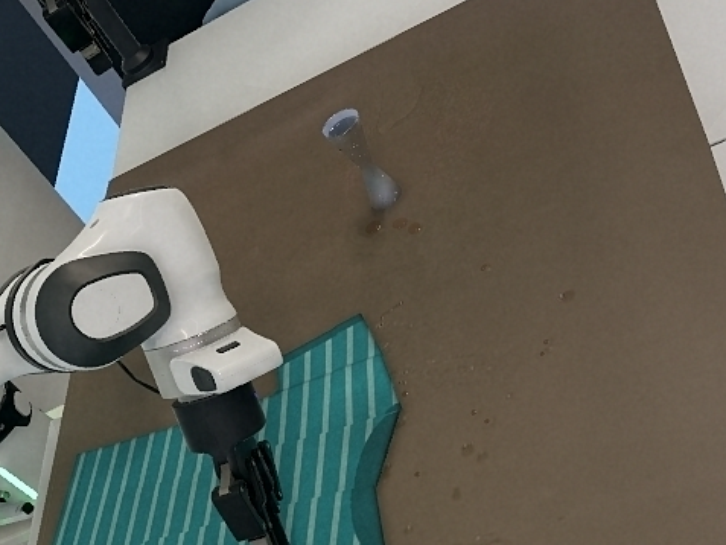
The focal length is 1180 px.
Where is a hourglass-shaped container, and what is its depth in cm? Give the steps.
Pixel: (378, 184)
Opposite edges: (335, 114), (388, 206)
Apparent span = sqrt((388 - 335)^2 + (206 - 114)^2) = 106 px
Physical span ≈ 12.4 cm
Distance from the camera = focal length * physical span / apparent span = 1180 * 12.4 / 106 = 138.0 cm
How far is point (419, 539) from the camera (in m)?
1.068
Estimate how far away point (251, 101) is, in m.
1.710
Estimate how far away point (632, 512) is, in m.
0.963
